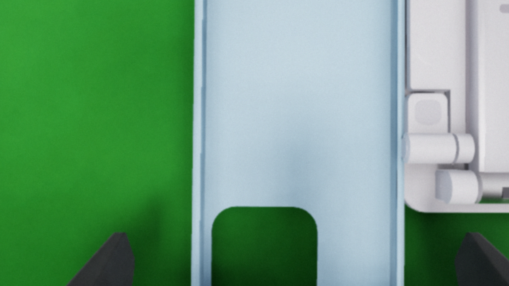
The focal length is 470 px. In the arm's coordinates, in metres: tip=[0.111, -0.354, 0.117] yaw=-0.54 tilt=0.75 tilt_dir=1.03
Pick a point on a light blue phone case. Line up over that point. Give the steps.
Light blue phone case: pixel (261, 68)
Spot straight below the gripper: (289, 221)
Error right in the image ≈ -0.011 m
Error up in the image ≈ 0.055 m
Image right, in the arm's axes = (cos(yaw), sin(yaw)) = (cos(-0.54), sin(-0.54)) = (0.858, -0.514)
Image up, in the arm's axes = (-sin(yaw), cos(yaw)) = (0.514, 0.858)
Move = error right · image right + error up · image up = -0.011 · (0.858, -0.514) + 0.055 · (0.514, 0.858) = (0.019, 0.053) m
Target = tip + move = (0.111, -0.354) + (0.019, 0.053) = (0.130, -0.301) m
Distance to move = √(0.019² + 0.053²) = 0.056 m
Already lined up (within 0.02 m)? 0.056 ≥ 0.02, so no
